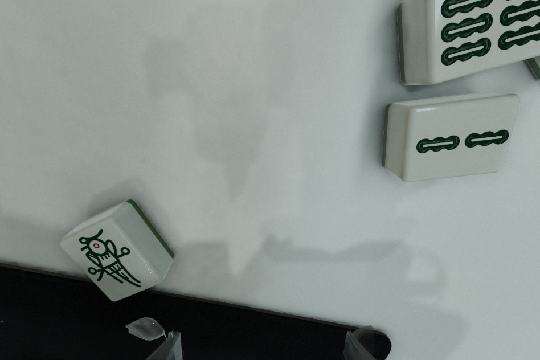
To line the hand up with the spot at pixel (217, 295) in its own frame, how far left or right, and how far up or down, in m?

left by 0.030 m, then down by 0.037 m

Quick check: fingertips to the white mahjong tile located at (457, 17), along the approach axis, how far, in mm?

34 mm

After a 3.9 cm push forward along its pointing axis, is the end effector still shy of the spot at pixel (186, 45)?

yes

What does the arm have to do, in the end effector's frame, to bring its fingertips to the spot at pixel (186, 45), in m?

left by 0.033 m, then up by 0.107 m, then forward by 0.055 m

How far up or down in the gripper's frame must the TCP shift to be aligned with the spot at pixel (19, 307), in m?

down by 0.041 m

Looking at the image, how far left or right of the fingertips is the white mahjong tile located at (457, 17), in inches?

right by 2.7 in

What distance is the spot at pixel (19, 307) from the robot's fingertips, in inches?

6.6 in

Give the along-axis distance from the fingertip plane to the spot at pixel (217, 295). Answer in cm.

5.8 cm

